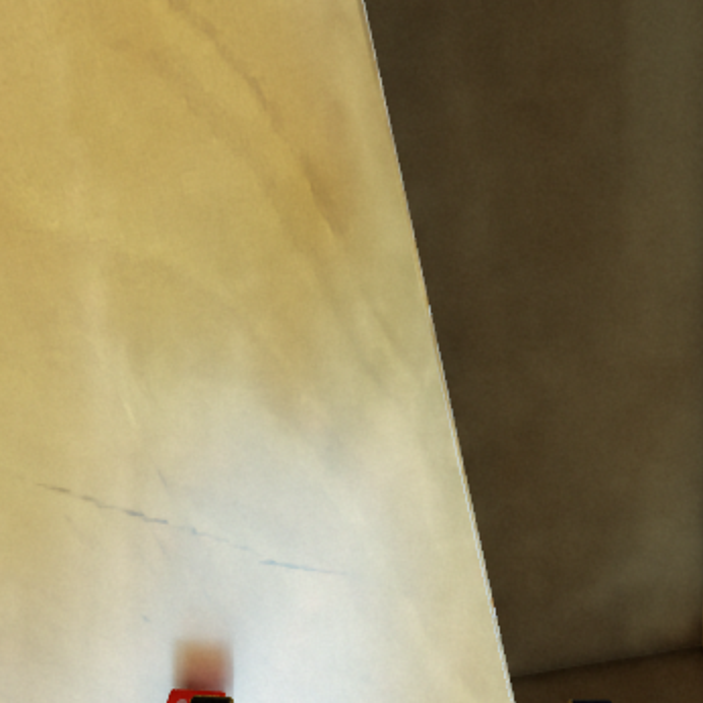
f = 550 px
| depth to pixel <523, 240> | 31.8 cm. |
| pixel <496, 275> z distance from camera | 32.9 cm. |
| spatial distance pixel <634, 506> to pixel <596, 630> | 14.5 cm. |
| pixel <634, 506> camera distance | 40.8 cm. |
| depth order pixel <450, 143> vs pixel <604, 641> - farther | Pixel <604, 641>. |
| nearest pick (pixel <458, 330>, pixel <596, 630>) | Pixel <458, 330>. |
